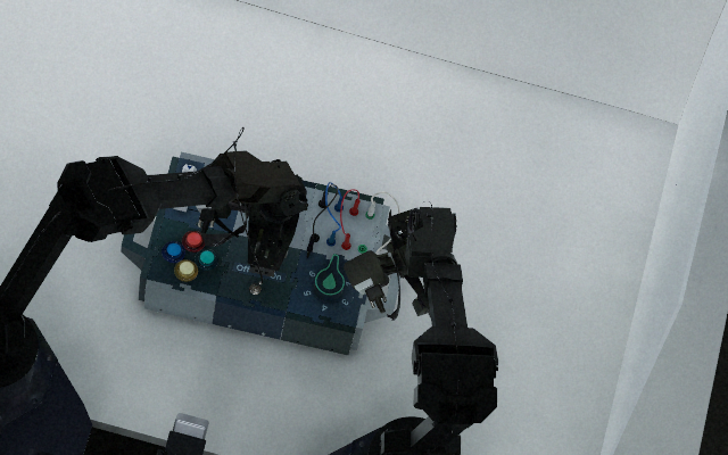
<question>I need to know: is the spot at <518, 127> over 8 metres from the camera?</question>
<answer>no</answer>
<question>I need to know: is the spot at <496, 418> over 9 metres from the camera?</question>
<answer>no</answer>
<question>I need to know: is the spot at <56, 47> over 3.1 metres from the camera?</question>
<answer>yes</answer>
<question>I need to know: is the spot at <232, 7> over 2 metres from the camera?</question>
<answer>yes</answer>
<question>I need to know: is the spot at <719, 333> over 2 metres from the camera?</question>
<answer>yes</answer>
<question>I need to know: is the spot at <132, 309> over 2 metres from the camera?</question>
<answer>yes</answer>
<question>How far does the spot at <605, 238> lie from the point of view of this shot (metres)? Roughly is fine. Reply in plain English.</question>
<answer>Approximately 4.0 metres.</answer>
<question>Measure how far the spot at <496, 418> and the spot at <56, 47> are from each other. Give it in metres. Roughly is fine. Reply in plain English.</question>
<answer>~0.9 metres</answer>
